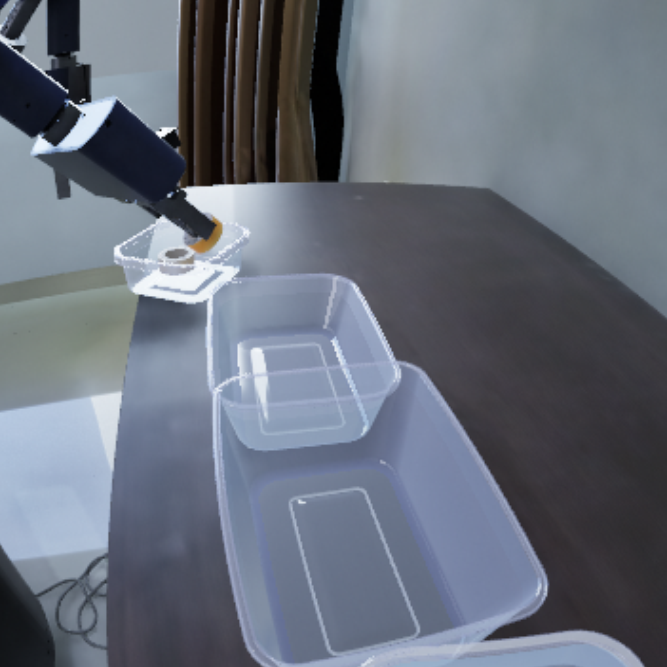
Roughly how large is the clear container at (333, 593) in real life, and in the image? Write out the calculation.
Physical size ≈ 16.1 cm
Edges: (309, 366), (409, 646)
Size in the image = sqrt((409 - 309)^2 + (646 - 366)^2) = 297 px
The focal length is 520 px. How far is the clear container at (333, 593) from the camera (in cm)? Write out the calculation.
Depth = focal length * physical size / size in the image = 520 * 16.1 / 297 = 28.2 cm
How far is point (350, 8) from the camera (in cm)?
161.2
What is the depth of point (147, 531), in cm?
27.3
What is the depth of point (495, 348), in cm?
47.4
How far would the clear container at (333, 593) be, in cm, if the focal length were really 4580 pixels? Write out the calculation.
Depth = focal length * physical size / size in the image = 4580 * 16.1 / 297 = 248.3 cm
